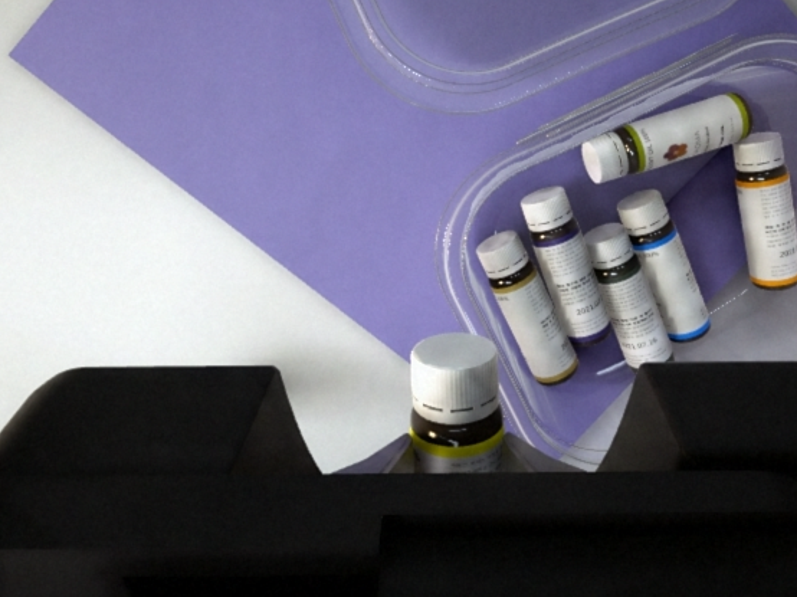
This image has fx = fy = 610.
Is the target, the white bottle seen at (668,256), left or right of where the fingers are?
a. left b. right
Answer: b. right
In the approach direction, what's the distance between the fingertips and the white bottle seen at (668,256)?
a. 0.135 meters b. 0.071 meters
Answer: a. 0.135 meters
